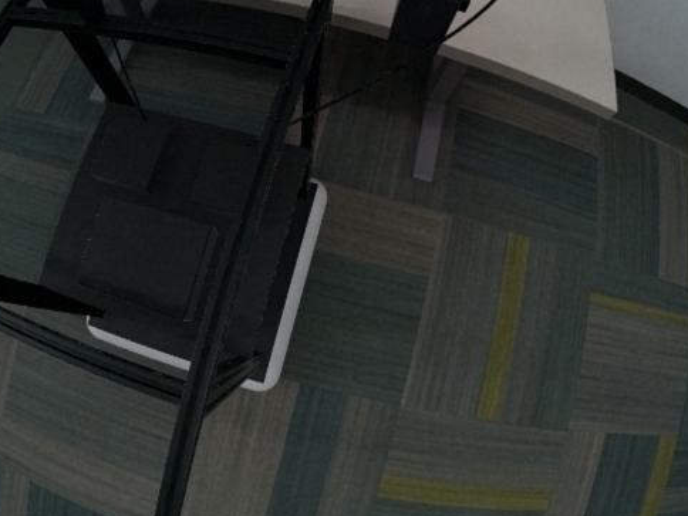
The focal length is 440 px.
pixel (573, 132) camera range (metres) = 1.5
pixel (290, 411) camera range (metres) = 1.2
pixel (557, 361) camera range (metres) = 1.3
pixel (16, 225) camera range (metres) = 1.2
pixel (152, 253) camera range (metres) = 0.6
